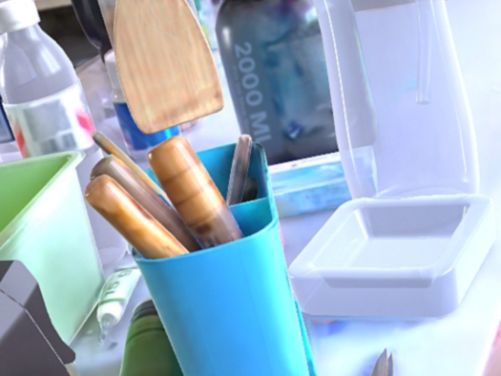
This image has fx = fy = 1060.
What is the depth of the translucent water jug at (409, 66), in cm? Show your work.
Real size ~ 9.5 cm
Edge pixels: (329, 82), (457, 57)
Apparent size = sqrt((457 - 329)**2 + (82 - 57)**2) = 130 px
Distance from the camera = focal length * real size / apparent size = 1060 * 9.5 / 130 = 77.5 cm
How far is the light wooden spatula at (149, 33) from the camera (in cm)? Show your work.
Real size ~ 4.8 cm
Edge pixels: (113, 46), (196, 18)
Apparent size = sqrt((196 - 113)**2 + (46 - 18)**2) = 88 px
Distance from the camera = focal length * real size / apparent size = 1060 * 4.8 / 88 = 57.8 cm
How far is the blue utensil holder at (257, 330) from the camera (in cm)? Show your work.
Real size ~ 7.1 cm
Edge pixels: (161, 321), (291, 290)
Apparent size = sqrt((291 - 161)**2 + (321 - 290)**2) = 134 px
Distance from the camera = focal length * real size / apparent size = 1060 * 7.1 / 134 = 56.2 cm
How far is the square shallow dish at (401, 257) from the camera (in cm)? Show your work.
Real size ~ 13.2 cm
Edge pixels: (293, 261), (486, 254)
Apparent size = sqrt((486 - 293)**2 + (261 - 254)**2) = 193 px
Distance from the camera = focal length * real size / apparent size = 1060 * 13.2 / 193 = 72.5 cm
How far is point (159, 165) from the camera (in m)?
0.576
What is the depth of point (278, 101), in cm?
93.9
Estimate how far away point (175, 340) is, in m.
0.570
